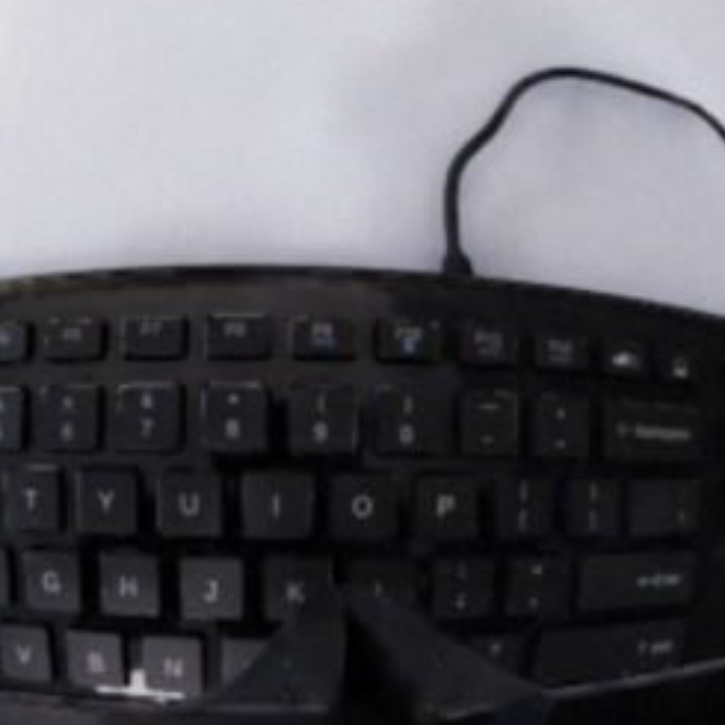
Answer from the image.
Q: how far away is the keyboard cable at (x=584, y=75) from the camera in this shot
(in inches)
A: Roughly 7.0 in.
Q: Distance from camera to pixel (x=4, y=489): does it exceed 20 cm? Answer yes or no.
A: no
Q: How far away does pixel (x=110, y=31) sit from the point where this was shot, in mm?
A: 171 mm from the camera.
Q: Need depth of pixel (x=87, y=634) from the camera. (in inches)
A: Its depth is about 4.2 in.
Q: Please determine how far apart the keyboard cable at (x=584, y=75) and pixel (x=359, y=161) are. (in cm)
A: I'd say 9.3 cm.
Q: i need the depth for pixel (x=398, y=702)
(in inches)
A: About 2.4 in from the camera.
